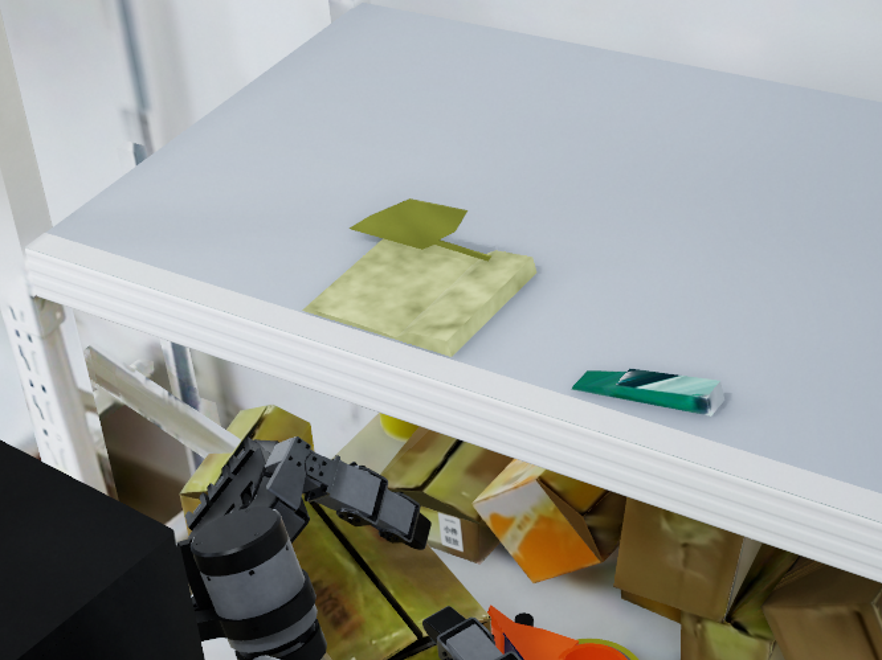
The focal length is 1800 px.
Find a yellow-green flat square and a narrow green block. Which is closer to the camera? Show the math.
Yellow-green flat square: at (403, 300), depth ≈ 134.8 cm
Narrow green block: at (662, 393), depth ≈ 120.7 cm
Comparison: 120.7 < 134.8
Closer to the camera: narrow green block
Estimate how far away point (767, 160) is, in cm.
144.4
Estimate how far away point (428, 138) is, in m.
1.545
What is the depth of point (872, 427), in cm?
116.9
